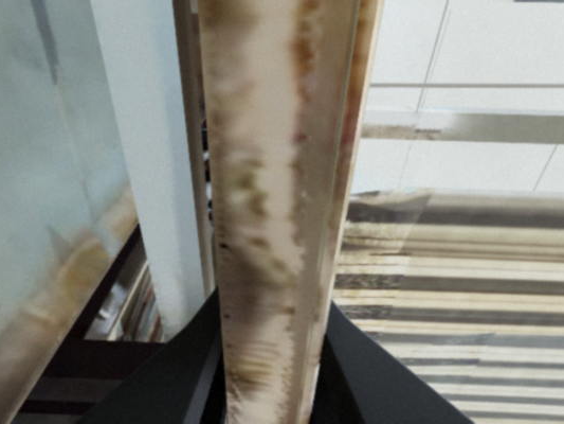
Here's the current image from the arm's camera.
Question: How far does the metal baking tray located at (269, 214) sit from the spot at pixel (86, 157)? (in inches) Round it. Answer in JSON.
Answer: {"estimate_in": 8}

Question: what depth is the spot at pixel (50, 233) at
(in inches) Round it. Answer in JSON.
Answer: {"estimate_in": 7}

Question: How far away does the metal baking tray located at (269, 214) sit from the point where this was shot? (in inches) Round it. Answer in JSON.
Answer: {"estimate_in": 2}

